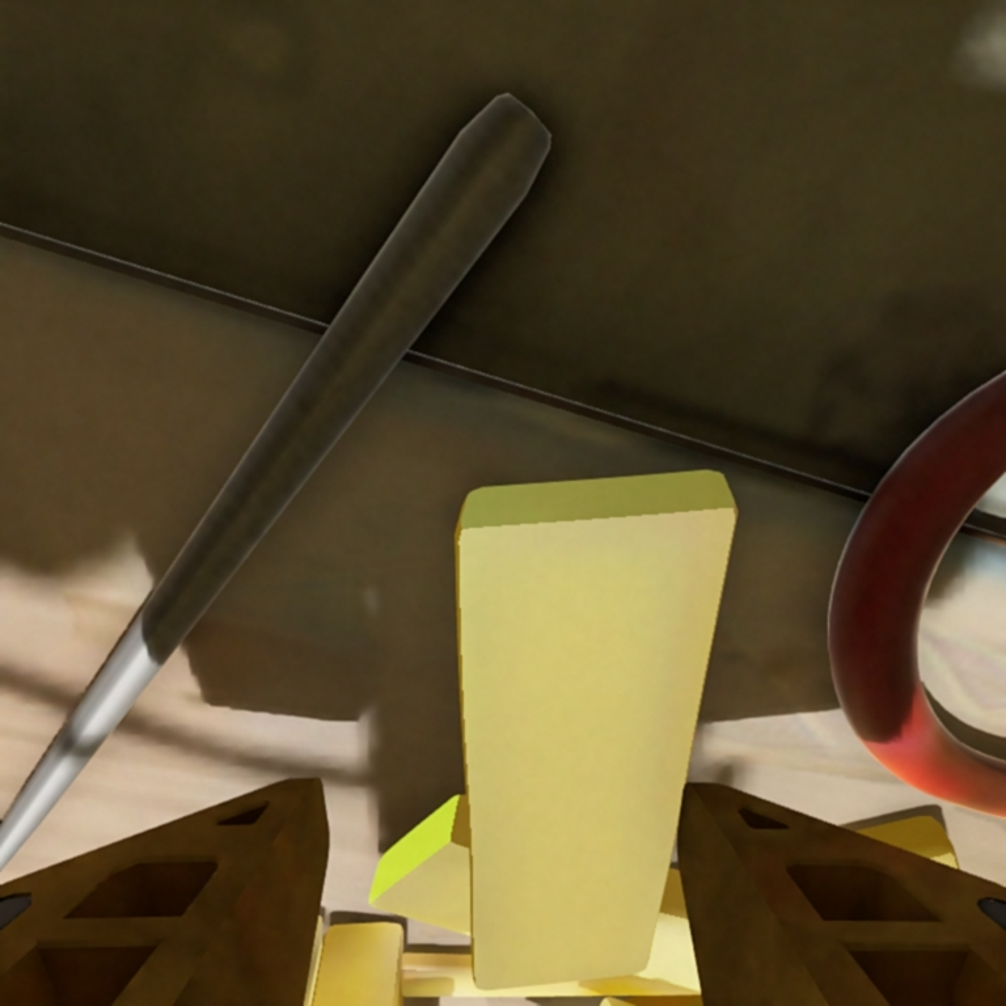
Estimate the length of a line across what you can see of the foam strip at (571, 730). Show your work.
Physical size ~ 3.1 cm
Edge pixels: (462, 734), (695, 727)
Size in the image = sqrt((695 - 462)**2 + (734 - 727)**2) = 233 px
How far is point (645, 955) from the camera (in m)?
0.109
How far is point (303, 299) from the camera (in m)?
0.069
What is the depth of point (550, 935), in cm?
10.5
